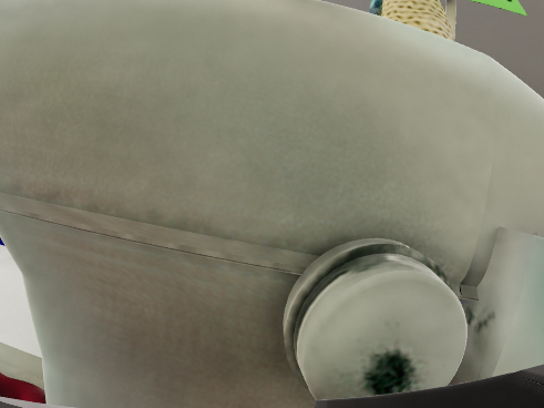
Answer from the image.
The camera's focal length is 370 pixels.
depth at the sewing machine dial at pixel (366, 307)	8.2 cm.
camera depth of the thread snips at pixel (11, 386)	18.6 cm.
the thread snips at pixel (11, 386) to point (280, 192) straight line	23.9 cm.
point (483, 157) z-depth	10.7 cm.
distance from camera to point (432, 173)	10.6 cm.
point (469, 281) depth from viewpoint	11.3 cm.
